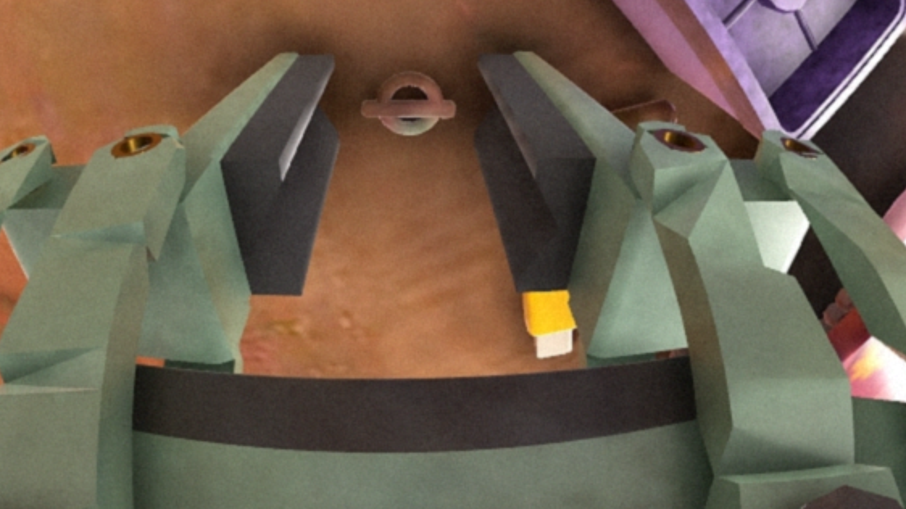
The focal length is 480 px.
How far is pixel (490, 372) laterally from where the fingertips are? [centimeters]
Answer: 2.8 cm to the right
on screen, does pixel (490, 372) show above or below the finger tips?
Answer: below
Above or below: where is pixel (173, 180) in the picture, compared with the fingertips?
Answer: below
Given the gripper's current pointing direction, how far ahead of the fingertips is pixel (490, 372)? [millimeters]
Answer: 7 mm
